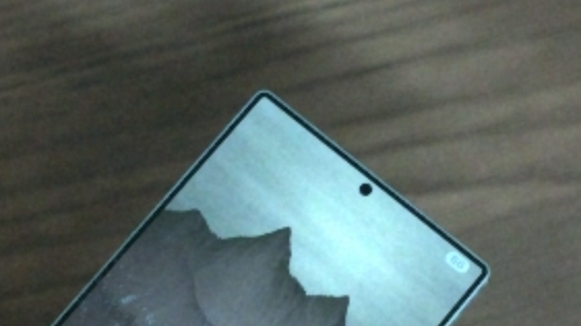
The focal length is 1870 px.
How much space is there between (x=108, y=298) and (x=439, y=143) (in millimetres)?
184

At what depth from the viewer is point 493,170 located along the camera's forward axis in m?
0.628

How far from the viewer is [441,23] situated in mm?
642

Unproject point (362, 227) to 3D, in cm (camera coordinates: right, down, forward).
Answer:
(1.9, 1.7, 48.3)

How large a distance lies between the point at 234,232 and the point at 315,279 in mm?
24

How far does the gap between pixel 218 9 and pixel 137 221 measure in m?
0.079

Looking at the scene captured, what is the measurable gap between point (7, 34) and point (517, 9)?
0.175 meters

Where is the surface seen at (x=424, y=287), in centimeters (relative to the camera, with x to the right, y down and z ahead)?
(3.4, 3.2, 47.8)

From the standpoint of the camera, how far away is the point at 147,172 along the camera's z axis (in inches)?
24.77

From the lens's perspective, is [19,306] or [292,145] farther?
[19,306]

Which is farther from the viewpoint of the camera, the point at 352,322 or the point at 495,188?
the point at 495,188

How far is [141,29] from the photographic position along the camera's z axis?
64.2cm

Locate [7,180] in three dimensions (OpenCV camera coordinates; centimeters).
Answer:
(-9.5, 0.6, 62.9)

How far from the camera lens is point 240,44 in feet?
2.102

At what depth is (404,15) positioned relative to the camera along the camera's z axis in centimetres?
64.3

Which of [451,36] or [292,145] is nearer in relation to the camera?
[292,145]

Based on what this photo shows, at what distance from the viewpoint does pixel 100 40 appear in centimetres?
64.2

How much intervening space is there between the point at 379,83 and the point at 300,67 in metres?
0.027

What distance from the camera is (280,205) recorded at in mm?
485

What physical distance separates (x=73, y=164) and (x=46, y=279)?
0.040 metres

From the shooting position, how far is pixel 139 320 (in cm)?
47.8
